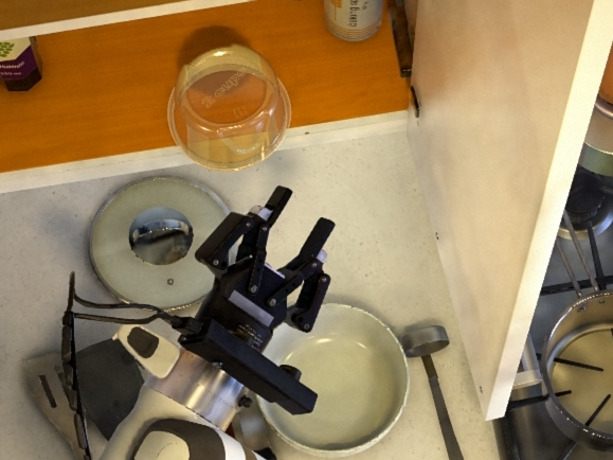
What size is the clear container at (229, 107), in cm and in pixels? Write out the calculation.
True size ≈ 11.7 cm
Edges: (194, 57), (259, 163)
Size in pixels = √((259 - 194)² + (163 - 57)²) = 124 px
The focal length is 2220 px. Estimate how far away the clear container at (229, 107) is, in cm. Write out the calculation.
Distance from the camera = focal length · true size / size in pixels = 2220 · 11.7 / 124 = 209.5 cm
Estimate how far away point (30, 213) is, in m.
2.681
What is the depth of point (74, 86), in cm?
213.7
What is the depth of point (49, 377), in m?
2.602
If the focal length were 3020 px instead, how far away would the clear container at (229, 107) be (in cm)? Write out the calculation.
Distance from the camera = focal length · true size / size in pixels = 3020 · 11.7 / 124 = 285.0 cm
